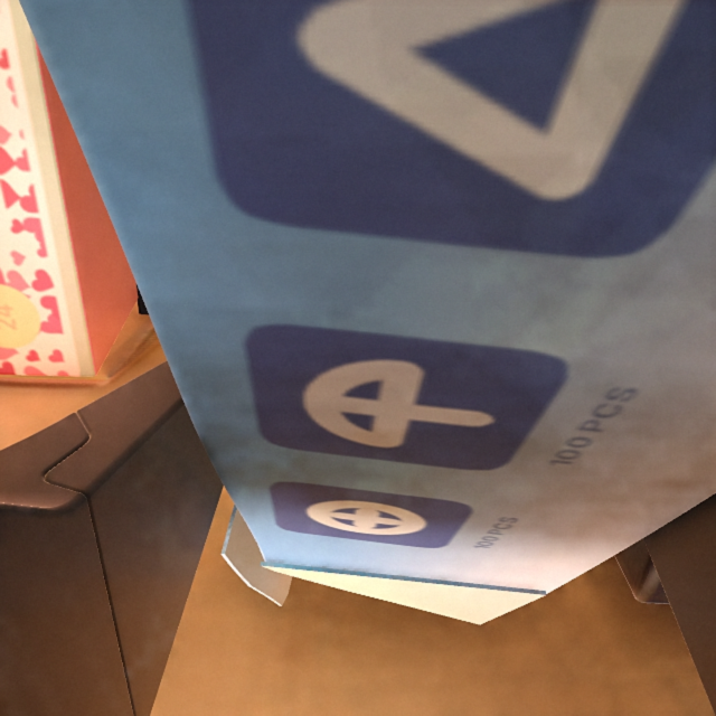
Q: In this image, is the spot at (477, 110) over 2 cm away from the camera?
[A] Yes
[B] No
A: [A] Yes
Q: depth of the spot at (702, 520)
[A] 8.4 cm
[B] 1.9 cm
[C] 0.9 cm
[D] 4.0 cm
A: [A] 8.4 cm
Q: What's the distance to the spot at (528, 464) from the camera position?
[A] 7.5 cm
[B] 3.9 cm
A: [A] 7.5 cm
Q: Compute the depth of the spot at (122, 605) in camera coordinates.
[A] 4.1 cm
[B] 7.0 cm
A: [B] 7.0 cm
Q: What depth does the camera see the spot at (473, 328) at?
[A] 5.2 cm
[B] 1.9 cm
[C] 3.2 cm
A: [A] 5.2 cm
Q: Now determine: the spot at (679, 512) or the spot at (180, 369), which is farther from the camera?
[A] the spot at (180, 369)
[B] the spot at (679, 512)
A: [B] the spot at (679, 512)
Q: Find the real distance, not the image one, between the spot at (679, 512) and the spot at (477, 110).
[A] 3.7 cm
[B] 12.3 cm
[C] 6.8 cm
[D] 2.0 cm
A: [C] 6.8 cm
